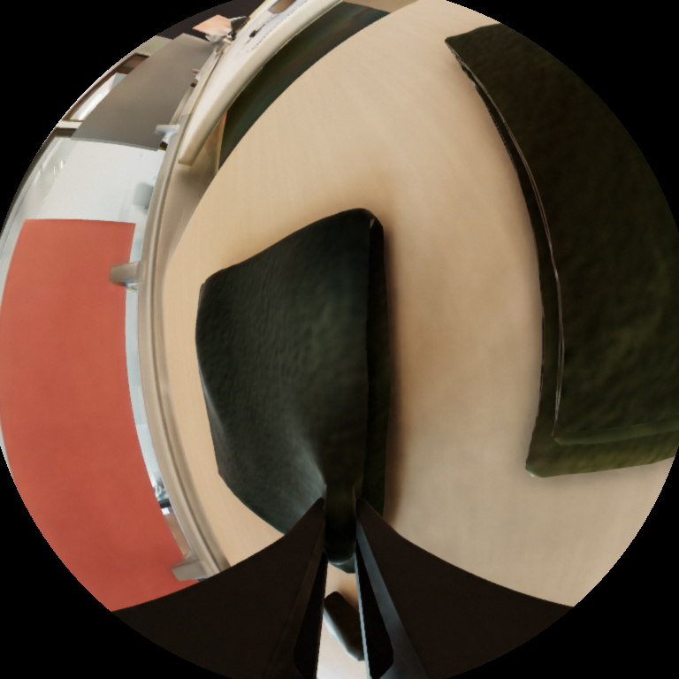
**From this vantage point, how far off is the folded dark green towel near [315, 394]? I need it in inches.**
About 3.1 in.

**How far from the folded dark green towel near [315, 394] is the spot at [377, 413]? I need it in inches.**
About 0.8 in.

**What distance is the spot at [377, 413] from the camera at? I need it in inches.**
About 3.0 in.

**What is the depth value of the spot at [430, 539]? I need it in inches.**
About 2.8 in.

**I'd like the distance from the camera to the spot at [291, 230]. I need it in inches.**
About 4.6 in.

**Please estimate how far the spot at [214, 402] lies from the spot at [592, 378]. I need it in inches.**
About 6.9 in.

